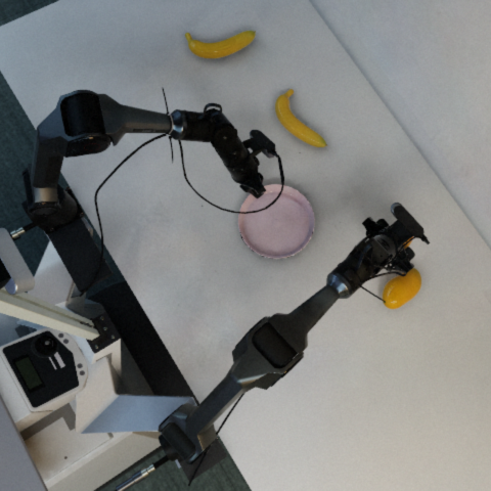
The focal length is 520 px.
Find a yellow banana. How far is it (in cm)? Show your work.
Position in the image: (215, 48)
Opposite edges: (188, 46), (249, 43)
Size in pixels = sqrt((249 - 188)^2 + (46 - 43)^2) = 61 px
Physical size: about 15.7 cm
Distance = focal length * physical size / size in pixels = 520 * 15.7 / 61 = 133.8 cm
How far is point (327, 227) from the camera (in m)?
1.29
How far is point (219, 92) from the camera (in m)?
1.34
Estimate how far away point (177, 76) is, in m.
1.34
